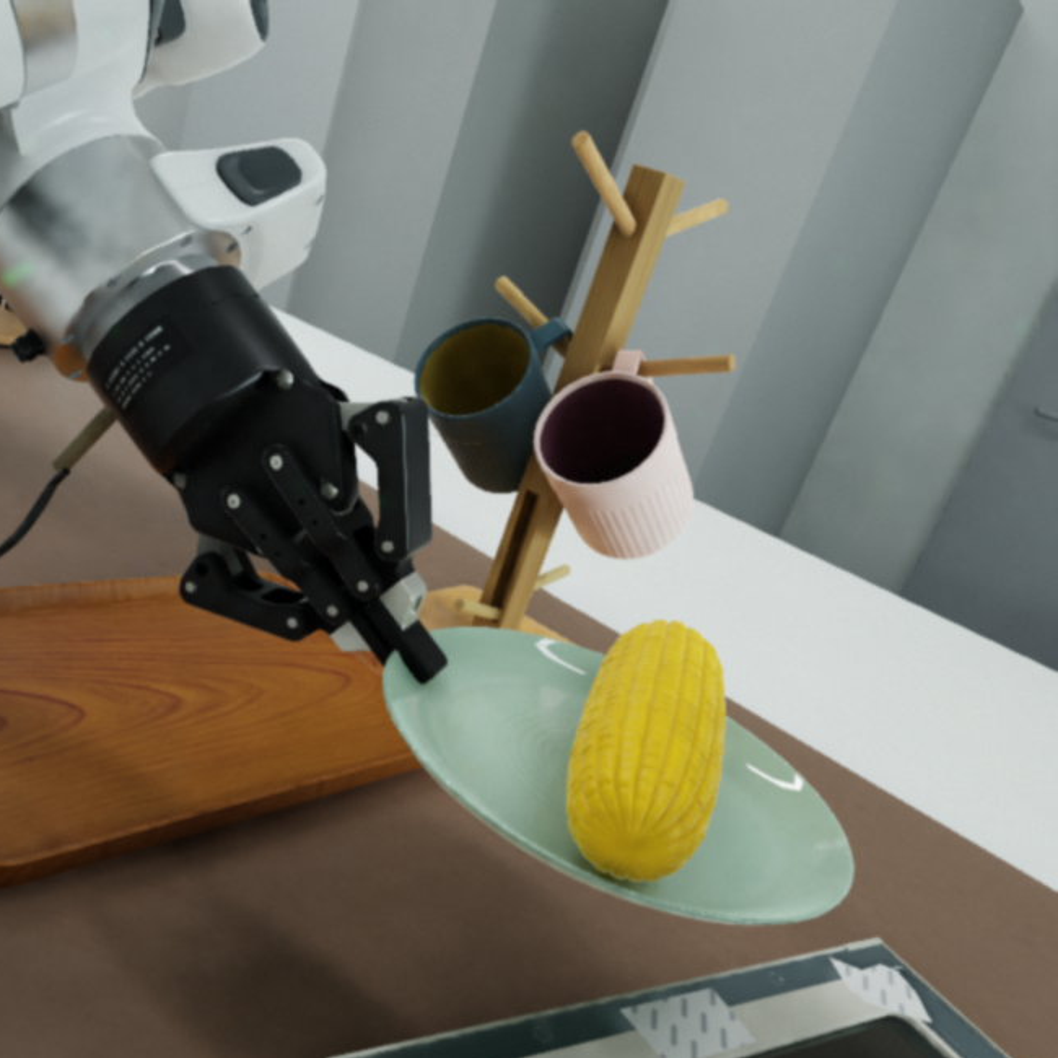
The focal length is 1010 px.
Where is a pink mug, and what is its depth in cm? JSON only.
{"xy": [627, 430], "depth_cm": 65.3}
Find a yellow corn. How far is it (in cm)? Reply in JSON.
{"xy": [653, 808], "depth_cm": 29.1}
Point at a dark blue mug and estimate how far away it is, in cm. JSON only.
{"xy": [485, 397], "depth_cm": 72.8}
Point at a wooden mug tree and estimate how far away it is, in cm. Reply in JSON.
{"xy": [633, 227], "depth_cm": 60.3}
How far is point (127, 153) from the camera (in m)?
0.370
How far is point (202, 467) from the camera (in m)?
0.400
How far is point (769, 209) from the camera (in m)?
2.033
